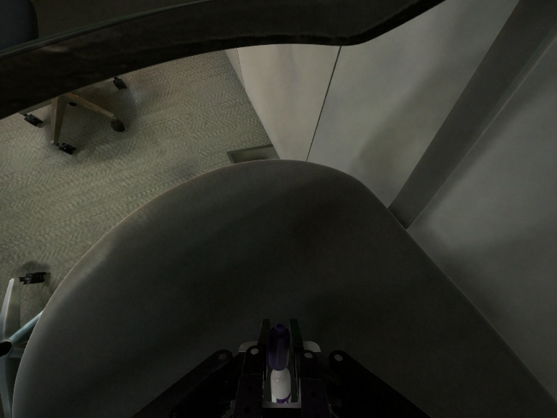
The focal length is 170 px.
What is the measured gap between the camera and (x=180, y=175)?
1.065 metres

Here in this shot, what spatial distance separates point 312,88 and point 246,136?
0.775 meters

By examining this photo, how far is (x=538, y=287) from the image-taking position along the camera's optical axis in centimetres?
19.6

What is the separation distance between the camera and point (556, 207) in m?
0.162

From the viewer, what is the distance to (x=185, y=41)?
12.0 cm

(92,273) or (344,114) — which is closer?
(92,273)

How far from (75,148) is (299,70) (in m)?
1.518

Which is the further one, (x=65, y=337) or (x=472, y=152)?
(x=472, y=152)

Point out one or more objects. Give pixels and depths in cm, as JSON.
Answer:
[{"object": "purple cylinder", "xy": [277, 356], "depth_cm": 13.2}]

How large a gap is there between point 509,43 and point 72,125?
196.3 centimetres

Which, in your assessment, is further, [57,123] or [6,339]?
[57,123]

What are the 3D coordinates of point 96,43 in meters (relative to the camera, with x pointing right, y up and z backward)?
(-0.112, 0.102, -0.103)

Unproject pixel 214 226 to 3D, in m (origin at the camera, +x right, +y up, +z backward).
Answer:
(-0.083, -0.022, -0.216)

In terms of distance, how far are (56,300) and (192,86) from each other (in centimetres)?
154.3

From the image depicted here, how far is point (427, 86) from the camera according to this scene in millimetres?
218

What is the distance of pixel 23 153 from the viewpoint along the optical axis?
1.102m

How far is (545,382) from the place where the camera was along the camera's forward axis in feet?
0.746

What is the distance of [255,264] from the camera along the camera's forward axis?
0.201 meters
